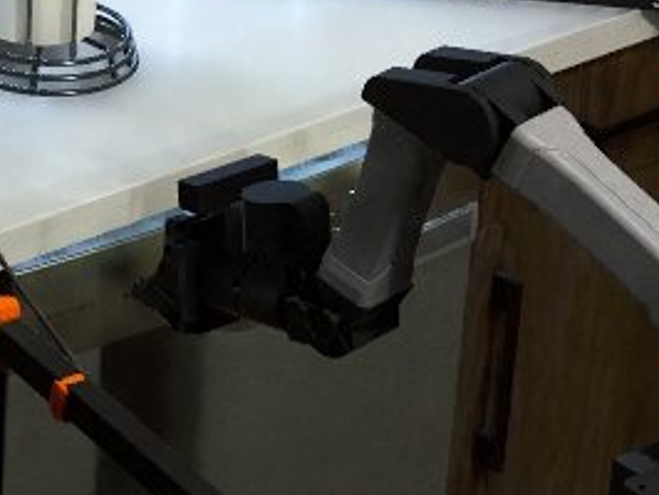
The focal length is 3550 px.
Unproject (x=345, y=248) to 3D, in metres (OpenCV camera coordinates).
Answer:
(0.013, 0.001, 2.858)

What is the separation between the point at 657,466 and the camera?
2.70 meters

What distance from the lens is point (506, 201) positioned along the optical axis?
11.432ft

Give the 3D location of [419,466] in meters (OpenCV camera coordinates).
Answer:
(0.089, 0.217, 3.513)

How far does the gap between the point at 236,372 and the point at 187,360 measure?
71mm

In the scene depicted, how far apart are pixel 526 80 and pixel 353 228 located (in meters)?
0.21

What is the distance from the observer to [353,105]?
324.3 cm

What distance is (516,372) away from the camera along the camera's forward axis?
3.60 meters

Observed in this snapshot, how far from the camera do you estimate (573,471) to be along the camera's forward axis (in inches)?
147.41

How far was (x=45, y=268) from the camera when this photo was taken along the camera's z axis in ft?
9.90

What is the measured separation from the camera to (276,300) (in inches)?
115.04

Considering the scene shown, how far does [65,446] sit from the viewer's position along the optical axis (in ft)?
10.25

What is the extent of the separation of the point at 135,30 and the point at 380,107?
0.64m

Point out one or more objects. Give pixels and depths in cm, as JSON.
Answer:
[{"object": "wire paper towel holder", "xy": [130, 48], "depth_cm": 327.2}]
